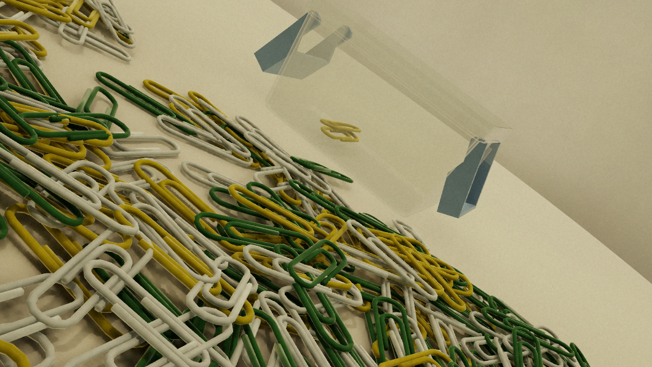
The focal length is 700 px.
Estimate the distance between the camera and the clear box at (422, 148). 22.8 cm.
what is distance of the yellow clip at (176, 245) to the camera 11.5 cm.
Tell me how far into the scene pixel (445, 281) sits, measured from the camera. 17.8 cm.
Need to know if pixel (3, 227) is further from the camera than pixel (308, 318). No.
